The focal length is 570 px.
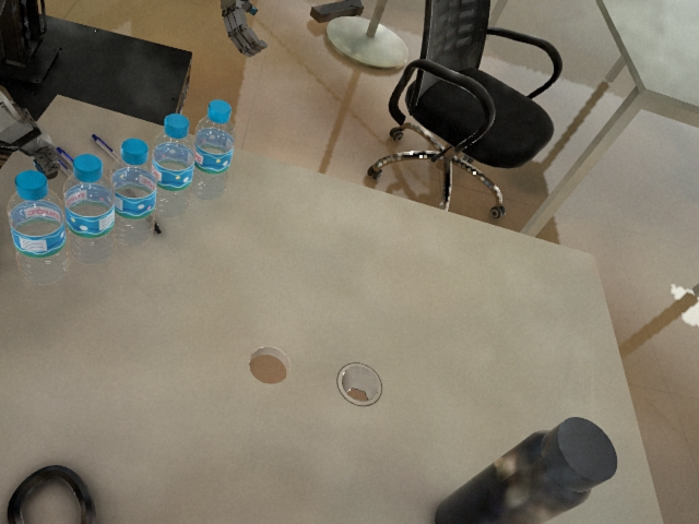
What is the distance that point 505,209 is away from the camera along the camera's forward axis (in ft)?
7.533

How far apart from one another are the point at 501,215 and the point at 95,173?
1887mm

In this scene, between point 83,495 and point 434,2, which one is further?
point 434,2

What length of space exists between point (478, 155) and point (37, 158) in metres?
1.462

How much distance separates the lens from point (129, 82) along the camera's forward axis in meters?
1.610

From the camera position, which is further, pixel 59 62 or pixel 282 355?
pixel 59 62

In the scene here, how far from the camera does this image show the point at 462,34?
6.685 feet

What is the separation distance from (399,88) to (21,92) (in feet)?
3.734

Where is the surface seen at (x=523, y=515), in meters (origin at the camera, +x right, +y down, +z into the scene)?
(0.167, 0.243, 0.552)

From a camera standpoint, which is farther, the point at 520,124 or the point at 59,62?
the point at 520,124

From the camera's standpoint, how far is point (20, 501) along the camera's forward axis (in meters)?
0.556

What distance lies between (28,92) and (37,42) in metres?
0.156

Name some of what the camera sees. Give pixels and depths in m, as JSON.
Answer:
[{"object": "office chair", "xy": [452, 81], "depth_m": 1.737}, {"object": "water bottle", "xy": [47, 259], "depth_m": 0.684}, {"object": "cable hole cover", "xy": [364, 377], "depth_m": 0.778}]

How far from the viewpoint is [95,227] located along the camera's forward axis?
0.700 m

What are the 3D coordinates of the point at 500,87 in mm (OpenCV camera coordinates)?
(563, -649, 2144)

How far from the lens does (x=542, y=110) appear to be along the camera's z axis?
211.1cm

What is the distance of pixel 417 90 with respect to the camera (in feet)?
6.216

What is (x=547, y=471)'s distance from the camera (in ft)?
1.693
